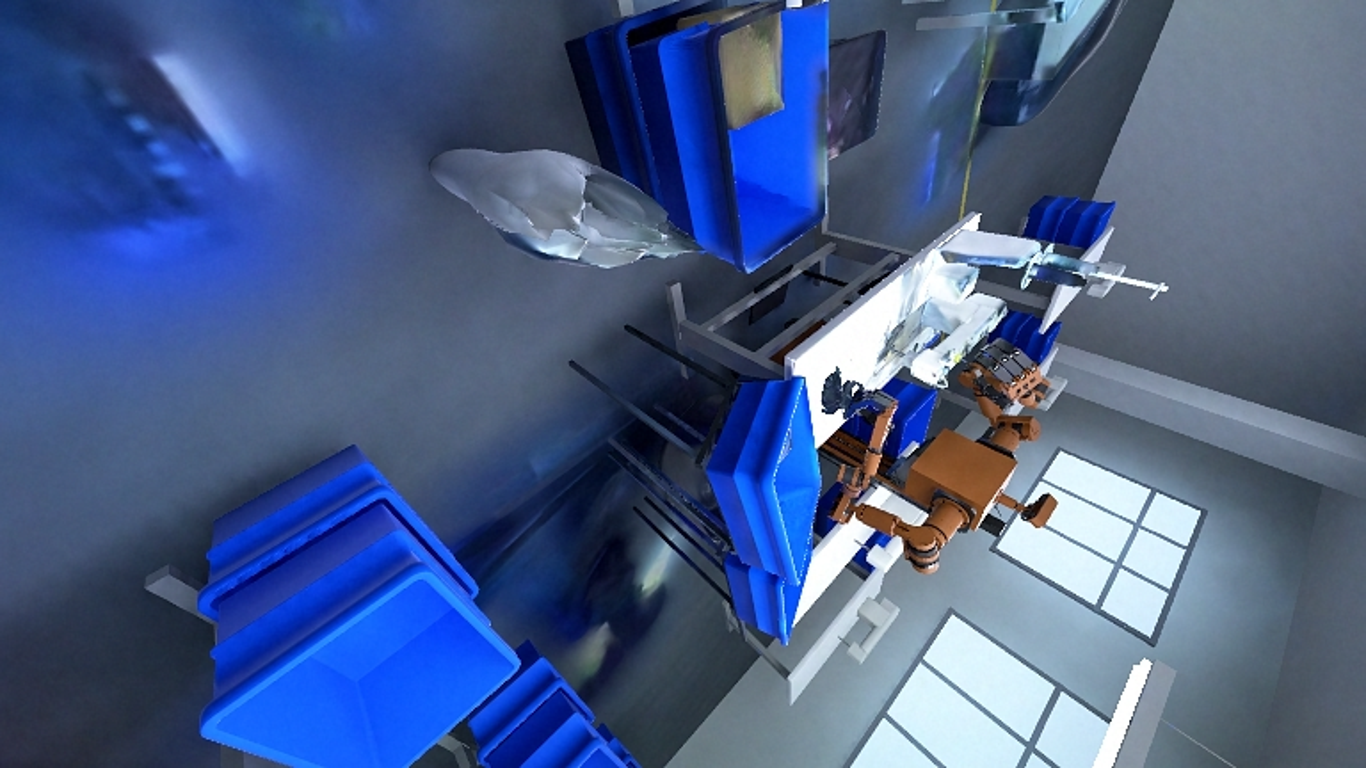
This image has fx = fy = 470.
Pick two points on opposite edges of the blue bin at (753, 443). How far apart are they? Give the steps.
True span ≈ 60.8 cm
Edges: (750, 382), (778, 575)
Apparent span = √((778 − 750)² + (575 − 382)²) = 195 px
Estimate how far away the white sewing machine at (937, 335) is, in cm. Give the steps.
True span ≈ 25.8 cm
Edges: (910, 313), (963, 357)
Apparent span = √((963 − 910)² + (357 − 313)²) = 69 px
Depth = focal length × true span ÷ apparent span = 470 × 25.8 ÷ 69 = 175.7 cm
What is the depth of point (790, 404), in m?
1.308
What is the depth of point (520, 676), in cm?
211.7
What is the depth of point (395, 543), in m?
1.053
